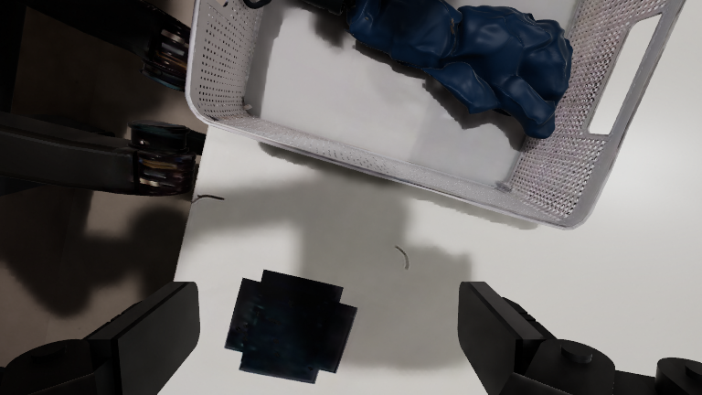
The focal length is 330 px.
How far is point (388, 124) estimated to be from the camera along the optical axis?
1.248ft

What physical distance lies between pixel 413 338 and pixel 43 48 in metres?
1.287

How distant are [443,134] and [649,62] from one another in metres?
0.183

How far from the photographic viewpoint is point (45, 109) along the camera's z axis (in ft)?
3.354

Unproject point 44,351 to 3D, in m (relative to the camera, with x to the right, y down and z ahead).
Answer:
(-0.058, 0.029, 0.063)

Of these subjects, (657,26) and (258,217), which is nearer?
(657,26)

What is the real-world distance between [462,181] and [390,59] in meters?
0.158

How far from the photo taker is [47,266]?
1133 millimetres

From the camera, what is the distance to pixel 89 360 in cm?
6.3

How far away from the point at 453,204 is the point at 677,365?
0.361 meters

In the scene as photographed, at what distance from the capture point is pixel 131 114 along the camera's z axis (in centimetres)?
105.0

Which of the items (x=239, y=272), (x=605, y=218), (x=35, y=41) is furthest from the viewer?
(x=35, y=41)

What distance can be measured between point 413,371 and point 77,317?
1.290 meters

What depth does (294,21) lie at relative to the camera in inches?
13.63

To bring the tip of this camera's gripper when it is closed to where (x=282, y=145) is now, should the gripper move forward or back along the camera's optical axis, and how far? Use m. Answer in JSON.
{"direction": "forward", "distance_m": 0.140}

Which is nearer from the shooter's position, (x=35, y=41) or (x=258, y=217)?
(x=258, y=217)

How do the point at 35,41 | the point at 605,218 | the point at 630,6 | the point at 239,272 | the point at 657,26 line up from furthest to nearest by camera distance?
the point at 35,41, the point at 605,218, the point at 239,272, the point at 630,6, the point at 657,26

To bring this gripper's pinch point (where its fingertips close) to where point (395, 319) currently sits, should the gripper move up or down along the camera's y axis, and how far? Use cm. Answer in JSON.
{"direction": "down", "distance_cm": 12.6}

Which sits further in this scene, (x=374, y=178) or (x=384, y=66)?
(x=374, y=178)

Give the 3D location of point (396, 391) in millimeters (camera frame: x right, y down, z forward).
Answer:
(64, 274, 472)

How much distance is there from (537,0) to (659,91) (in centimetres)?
19.7

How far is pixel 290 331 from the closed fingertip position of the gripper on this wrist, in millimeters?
353

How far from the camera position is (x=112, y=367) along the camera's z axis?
7.2cm

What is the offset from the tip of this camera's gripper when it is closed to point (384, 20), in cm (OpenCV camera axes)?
(3.8, -19.9, 19.3)

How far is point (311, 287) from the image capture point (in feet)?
1.384

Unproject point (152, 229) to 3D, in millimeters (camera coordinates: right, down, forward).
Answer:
(-676, 107, 1139)

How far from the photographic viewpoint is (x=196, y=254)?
1.304ft
